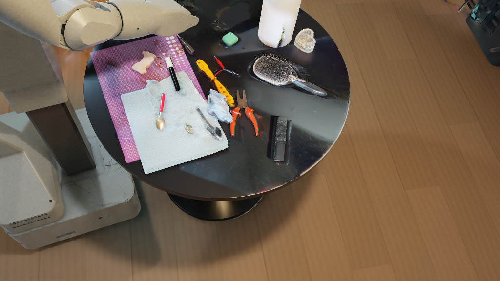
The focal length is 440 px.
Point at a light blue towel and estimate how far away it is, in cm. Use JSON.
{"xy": [201, 142], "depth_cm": 134.8}
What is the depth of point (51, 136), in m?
1.53
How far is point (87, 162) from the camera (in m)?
1.76
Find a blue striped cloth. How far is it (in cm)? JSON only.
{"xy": [219, 102], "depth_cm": 139.0}
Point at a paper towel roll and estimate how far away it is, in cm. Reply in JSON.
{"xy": [283, 12], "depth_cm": 143.9}
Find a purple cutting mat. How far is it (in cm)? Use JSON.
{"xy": [122, 60], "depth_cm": 148.8}
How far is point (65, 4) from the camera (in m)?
1.00
